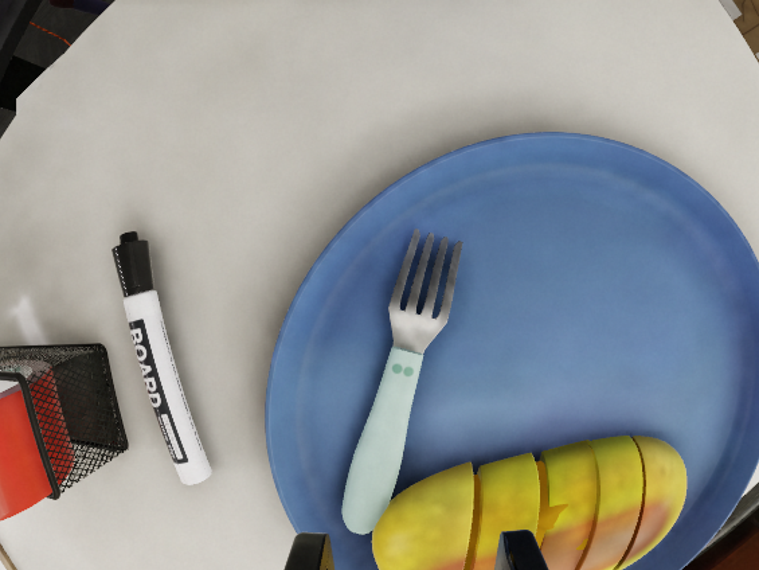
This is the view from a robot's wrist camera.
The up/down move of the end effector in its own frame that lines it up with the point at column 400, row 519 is 0.042 metres down.
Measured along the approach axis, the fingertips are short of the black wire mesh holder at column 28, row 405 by 0.035 metres.
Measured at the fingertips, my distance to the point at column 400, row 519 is 0.081 metres.
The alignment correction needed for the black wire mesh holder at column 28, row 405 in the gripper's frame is 0.156 metres to the left and 0.013 metres up.
